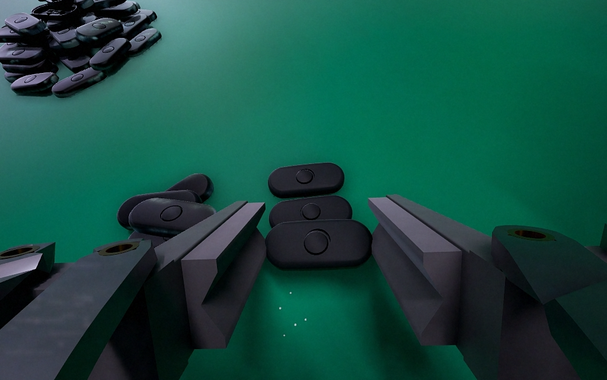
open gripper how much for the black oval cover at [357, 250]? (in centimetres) 2.1
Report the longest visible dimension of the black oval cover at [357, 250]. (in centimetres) 4.3
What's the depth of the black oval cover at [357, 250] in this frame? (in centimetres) 10.3
